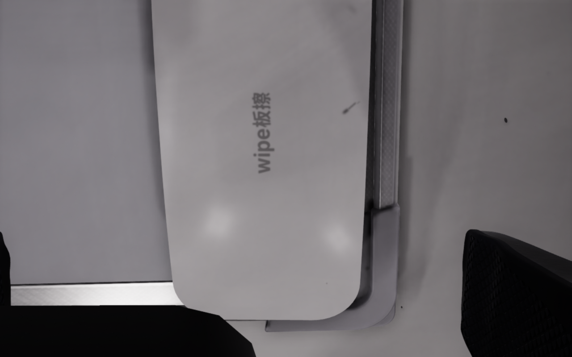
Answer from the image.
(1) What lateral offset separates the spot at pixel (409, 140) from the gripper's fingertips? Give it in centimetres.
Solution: 5.6 centimetres to the right, approximately.
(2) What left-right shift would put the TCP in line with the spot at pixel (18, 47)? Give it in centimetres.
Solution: Looks like 7.6 centimetres to the left.
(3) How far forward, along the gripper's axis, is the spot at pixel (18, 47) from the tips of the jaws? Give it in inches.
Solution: Approx. 2.7 inches.
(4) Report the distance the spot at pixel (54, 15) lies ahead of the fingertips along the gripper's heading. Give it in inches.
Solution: 2.7 inches forward.
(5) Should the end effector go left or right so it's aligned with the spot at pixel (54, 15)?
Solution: Looks like left.
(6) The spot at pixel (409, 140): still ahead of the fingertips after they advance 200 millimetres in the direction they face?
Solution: no
